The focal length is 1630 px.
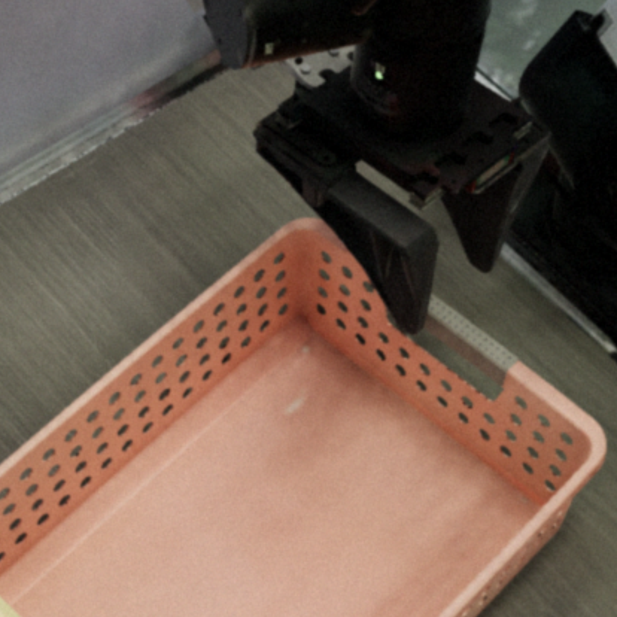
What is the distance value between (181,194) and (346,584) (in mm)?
276

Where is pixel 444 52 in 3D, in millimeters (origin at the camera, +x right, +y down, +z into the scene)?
(59, -112, 716)

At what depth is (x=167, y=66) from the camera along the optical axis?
1.101 meters

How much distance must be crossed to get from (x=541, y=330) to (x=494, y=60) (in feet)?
0.678

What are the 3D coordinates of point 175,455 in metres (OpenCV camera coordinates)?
(-0.072, 0.080, 0.886)

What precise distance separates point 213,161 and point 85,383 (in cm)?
17.4

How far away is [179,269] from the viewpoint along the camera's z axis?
96.0 cm

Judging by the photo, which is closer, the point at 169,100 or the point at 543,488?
the point at 543,488

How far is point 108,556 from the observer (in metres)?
0.853

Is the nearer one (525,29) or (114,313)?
(114,313)

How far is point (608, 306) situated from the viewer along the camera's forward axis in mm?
922

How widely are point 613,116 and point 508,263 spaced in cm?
17.0

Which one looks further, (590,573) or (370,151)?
(590,573)

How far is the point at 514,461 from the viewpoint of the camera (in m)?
0.862

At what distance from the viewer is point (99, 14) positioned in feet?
3.341

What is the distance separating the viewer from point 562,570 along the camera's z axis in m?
0.852

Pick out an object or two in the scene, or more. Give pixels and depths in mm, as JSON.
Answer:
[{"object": "empty pink basket", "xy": [270, 565], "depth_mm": 850}]

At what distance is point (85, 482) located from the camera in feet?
2.888
